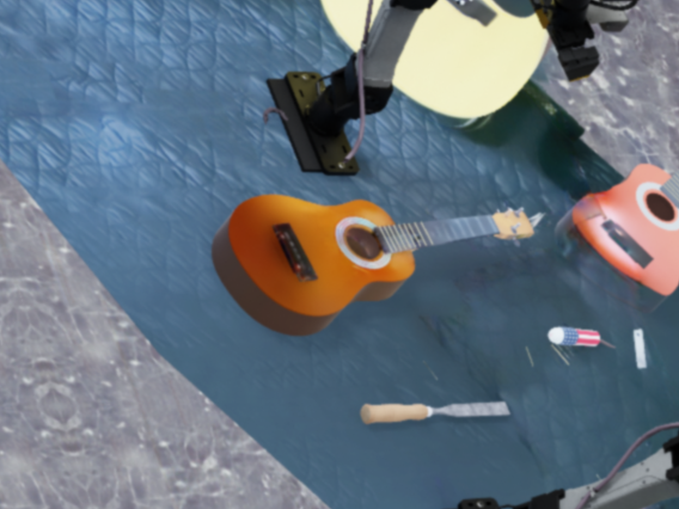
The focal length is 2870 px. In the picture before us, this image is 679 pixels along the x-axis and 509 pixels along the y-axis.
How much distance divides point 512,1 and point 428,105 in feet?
0.77

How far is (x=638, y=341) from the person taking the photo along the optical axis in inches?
185.84

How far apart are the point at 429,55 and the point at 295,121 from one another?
0.901 ft

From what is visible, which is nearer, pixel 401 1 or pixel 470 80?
pixel 401 1

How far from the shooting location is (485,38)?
4.68 m

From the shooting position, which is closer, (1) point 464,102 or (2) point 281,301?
(2) point 281,301

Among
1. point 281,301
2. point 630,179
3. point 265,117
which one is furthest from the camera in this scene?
point 630,179

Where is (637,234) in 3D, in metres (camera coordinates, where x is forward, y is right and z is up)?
(4.788, 0.498, 0.033)

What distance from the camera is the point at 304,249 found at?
4.36m

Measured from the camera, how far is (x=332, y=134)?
4.60 metres

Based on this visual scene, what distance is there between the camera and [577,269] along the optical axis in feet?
15.57

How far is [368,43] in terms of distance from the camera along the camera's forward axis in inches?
175.66

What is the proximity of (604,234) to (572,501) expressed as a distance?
0.72 m

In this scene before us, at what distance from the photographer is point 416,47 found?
15.472ft

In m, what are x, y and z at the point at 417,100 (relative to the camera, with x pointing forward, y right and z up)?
(4.750, 0.130, 0.254)

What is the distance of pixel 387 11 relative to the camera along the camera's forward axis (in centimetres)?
438.5

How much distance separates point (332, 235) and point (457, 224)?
9.99 inches
